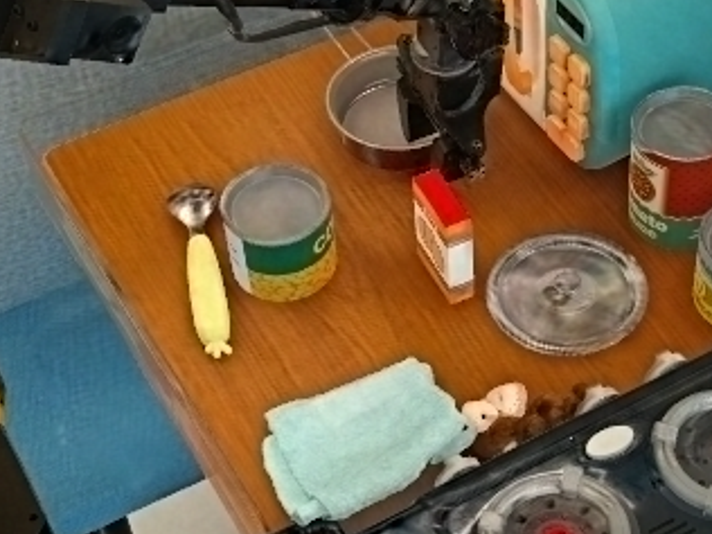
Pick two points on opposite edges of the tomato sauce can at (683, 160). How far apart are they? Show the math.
Real span ≈ 10.3 cm
Opposite edges: (680, 249), (686, 85)
Span in the image = √((686 - 680)² + (249 - 85)²) = 164 px
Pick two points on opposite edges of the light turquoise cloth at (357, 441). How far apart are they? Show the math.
Real span ≈ 11.5 cm
Opposite edges: (270, 479), (454, 400)
Span in the image = √((454 - 270)² + (479 - 400)²) = 200 px
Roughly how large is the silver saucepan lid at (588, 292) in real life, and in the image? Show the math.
Real span ≈ 10.1 cm
Opposite edges: (487, 292), (648, 292)
Span in the image = 648 - 487 = 161 px
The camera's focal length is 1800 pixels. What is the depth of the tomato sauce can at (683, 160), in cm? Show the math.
Depth = focal length × real span / span in the image = 1800 × 10.3 / 164 = 113.0 cm
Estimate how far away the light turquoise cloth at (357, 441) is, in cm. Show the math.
Depth = focal length × real span / span in the image = 1800 × 11.5 / 200 = 103.5 cm
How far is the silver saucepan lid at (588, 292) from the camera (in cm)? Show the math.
Depth = focal length × real span / span in the image = 1800 × 10.1 / 161 = 112.9 cm
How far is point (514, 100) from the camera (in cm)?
123.0
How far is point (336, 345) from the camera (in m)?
1.100
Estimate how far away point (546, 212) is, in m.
1.168
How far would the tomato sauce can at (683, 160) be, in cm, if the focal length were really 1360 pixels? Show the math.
Depth = focal length × real span / span in the image = 1360 × 10.3 / 164 = 85.4 cm
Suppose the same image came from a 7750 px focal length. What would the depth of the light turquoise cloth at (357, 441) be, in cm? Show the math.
Depth = focal length × real span / span in the image = 7750 × 11.5 / 200 = 445.6 cm
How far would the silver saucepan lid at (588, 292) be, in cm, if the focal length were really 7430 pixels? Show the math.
Depth = focal length × real span / span in the image = 7430 × 10.1 / 161 = 466.1 cm
